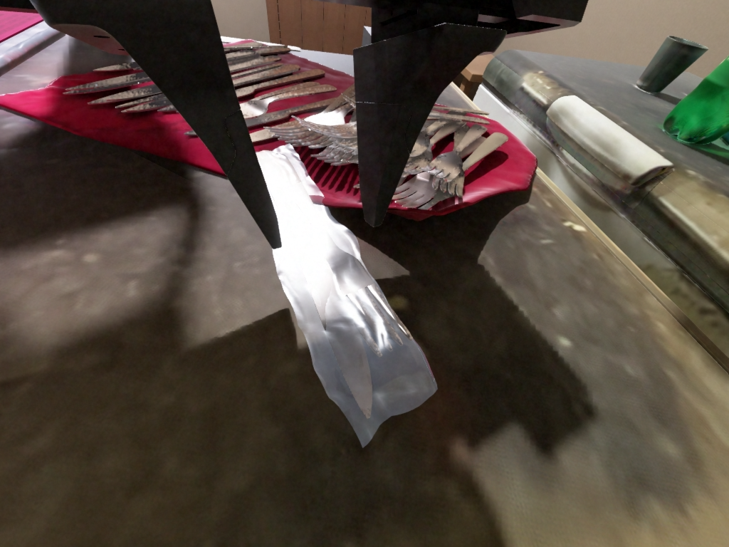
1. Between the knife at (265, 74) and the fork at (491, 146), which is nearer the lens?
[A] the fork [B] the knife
A
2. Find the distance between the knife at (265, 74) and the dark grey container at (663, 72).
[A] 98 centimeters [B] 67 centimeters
B
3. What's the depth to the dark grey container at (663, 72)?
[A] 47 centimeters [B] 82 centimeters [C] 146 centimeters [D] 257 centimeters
A
